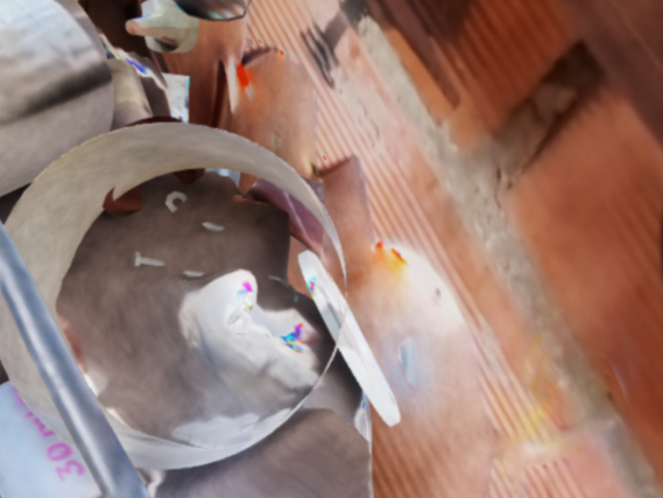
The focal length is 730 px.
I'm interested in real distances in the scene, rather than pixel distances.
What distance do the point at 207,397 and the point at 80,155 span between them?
93mm

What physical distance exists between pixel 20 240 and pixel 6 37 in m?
0.068

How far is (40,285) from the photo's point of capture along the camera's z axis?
257 millimetres

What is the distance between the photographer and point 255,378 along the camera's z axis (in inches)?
10.45

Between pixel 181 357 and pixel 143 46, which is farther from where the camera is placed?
pixel 143 46

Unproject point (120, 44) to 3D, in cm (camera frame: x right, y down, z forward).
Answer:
(-9.7, -9.4, 36.9)

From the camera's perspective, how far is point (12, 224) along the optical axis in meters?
0.229

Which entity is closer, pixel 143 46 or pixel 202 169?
pixel 202 169

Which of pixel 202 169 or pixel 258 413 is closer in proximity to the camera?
pixel 258 413

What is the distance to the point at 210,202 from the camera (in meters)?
0.292

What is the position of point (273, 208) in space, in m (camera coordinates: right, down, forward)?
(-0.021, -0.015, 0.285)

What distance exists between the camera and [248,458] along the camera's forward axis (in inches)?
9.11

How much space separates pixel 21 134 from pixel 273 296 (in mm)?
98

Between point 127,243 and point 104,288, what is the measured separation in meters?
0.021

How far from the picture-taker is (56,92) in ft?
0.858

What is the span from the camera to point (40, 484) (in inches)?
9.50

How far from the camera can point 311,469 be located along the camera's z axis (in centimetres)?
24.1

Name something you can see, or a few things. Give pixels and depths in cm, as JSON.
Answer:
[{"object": "translucent ring", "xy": [78, 200], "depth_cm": 26.0}]
